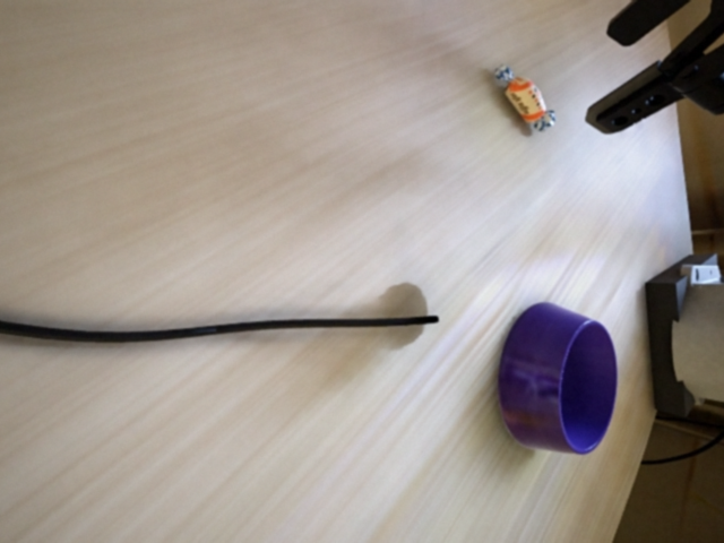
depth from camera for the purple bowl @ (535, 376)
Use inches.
9
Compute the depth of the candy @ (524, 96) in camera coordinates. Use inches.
9
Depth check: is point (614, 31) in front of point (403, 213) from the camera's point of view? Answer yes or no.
No
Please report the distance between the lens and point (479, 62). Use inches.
9
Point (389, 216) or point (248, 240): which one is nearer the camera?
point (248, 240)
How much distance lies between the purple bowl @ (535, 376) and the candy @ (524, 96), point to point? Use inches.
8
